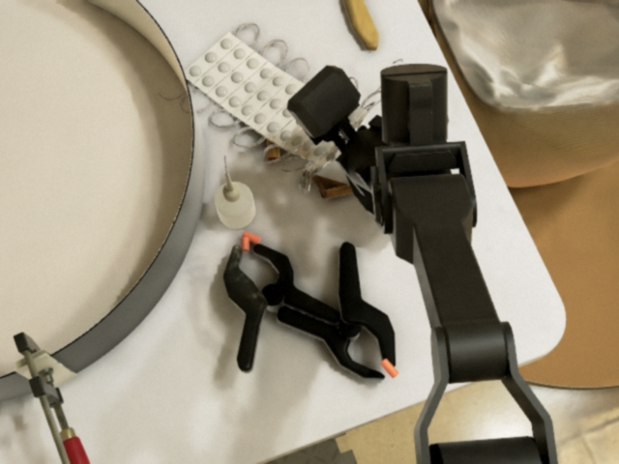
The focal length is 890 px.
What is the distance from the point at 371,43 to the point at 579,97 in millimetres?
292

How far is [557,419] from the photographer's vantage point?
164.3cm

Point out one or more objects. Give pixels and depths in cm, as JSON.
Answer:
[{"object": "white domed sheet", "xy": [233, 67], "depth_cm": 103.5}, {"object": "wooden paint brush", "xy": [362, 27], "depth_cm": 104.4}, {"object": "red handled bar clamp", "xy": [44, 392], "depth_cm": 79.2}, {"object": "black spring clamp", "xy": [331, 336], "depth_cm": 91.5}, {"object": "white glue bottle", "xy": [236, 213], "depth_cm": 93.6}]

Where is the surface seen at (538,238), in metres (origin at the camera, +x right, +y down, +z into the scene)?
(0.443, 0.012, 1.727)

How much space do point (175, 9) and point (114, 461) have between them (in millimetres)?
526

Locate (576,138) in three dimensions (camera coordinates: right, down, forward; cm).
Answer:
(36.3, -12.7, 120.8)

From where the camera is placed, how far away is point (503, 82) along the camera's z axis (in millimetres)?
1148

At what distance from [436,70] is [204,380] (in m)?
0.397

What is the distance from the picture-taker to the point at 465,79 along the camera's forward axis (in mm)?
1098

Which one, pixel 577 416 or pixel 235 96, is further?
pixel 577 416

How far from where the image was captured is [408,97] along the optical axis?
2.410 ft

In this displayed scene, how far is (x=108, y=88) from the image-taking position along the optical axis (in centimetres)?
103.1

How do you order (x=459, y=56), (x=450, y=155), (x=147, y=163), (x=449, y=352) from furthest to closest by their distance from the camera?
1. (x=459, y=56)
2. (x=147, y=163)
3. (x=450, y=155)
4. (x=449, y=352)

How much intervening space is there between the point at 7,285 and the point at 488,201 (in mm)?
527

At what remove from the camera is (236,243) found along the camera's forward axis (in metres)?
0.971

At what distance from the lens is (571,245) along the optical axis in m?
1.722

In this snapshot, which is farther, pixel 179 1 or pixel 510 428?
pixel 510 428

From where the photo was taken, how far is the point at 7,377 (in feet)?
2.758
